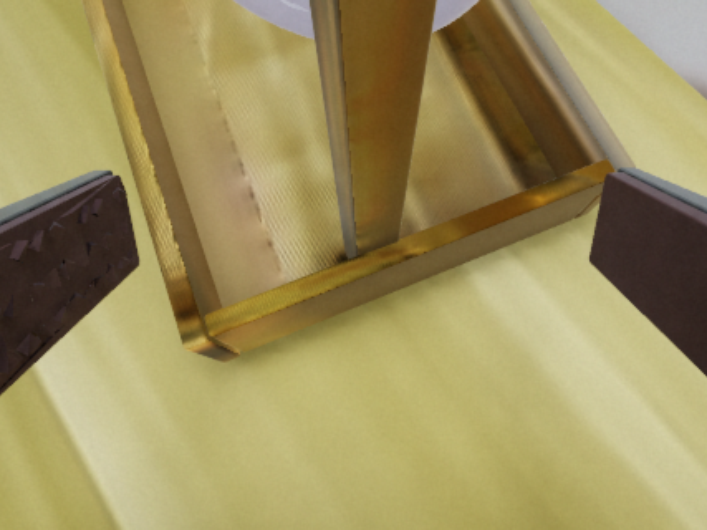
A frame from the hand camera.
The depth of the spot at pixel (512, 143) is 7 in.
The distance between the camera and the spot at pixel (219, 274) comes out to 7 in.
The range from the camera to the spot at pixel (485, 63) is 8 in.
The distance between the camera and the spot at pixel (181, 78) comes out to 8 in.
The distance between the lens and the spot at pixel (302, 130) is 8 in.
